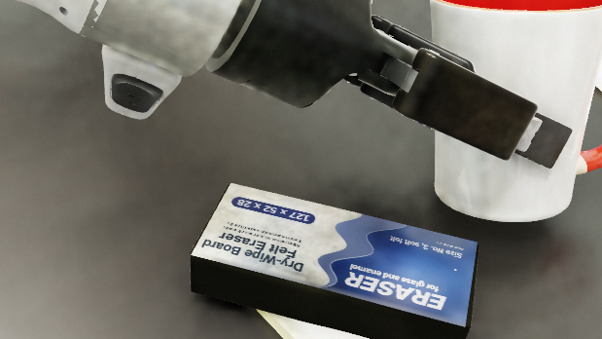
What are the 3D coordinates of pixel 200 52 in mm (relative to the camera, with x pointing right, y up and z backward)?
(-40, 47, -284)

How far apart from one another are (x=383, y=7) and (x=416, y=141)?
17.5 cm

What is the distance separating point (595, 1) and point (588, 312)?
158 mm

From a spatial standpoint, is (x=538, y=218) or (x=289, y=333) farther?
(x=538, y=218)

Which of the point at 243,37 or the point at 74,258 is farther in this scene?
the point at 74,258

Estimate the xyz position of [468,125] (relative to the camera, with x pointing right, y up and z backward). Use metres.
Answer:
(0.068, 0.018, -0.288)

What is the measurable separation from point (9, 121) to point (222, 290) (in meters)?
0.205

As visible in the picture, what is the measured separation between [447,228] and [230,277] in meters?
0.134

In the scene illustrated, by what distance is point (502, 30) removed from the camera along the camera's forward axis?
321 millimetres

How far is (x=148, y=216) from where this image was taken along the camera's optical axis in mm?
389

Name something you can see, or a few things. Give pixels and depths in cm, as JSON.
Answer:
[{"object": "eraser box", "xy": [422, 287], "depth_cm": 31.1}]

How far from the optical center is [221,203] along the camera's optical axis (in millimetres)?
346

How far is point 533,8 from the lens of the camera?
1.286 ft

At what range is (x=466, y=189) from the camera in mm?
366

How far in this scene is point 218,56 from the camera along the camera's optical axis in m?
0.308

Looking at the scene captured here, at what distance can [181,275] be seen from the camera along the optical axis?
0.359 m

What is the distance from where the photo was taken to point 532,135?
0.316 meters

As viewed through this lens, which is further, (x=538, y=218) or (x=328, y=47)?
(x=538, y=218)
